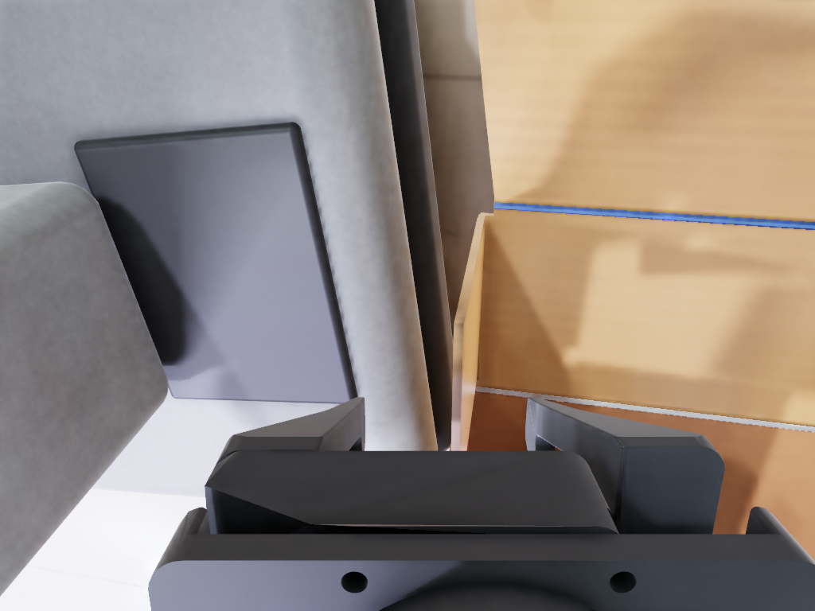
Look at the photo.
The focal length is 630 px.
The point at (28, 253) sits 25 centimeters from the gripper's fingertips.
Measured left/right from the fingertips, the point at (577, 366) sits 6 centimeters right.
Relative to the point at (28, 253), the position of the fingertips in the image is lower.
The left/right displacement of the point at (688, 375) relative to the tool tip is 11 centimeters right.
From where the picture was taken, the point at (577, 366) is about 27 centimeters away.
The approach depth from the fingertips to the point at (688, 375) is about 6 centimeters.
